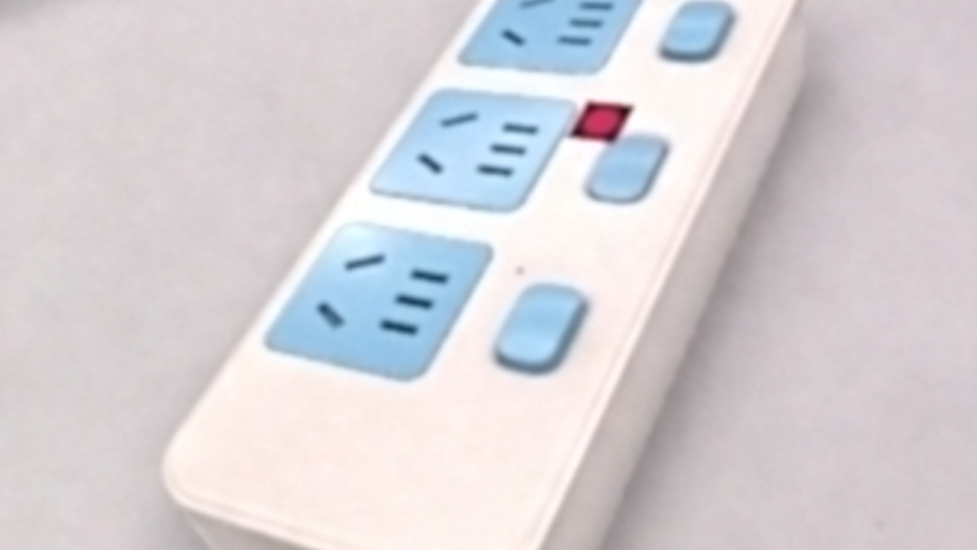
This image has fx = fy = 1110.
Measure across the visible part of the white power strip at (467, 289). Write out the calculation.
Physical size ≈ 7.5 cm
Edges: (321, 225), (672, 379)
Size in the image = √((672 - 321)² + (379 - 225)²) = 383 px
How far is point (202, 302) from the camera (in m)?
0.26
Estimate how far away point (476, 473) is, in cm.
17.4
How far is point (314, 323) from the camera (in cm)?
20.4
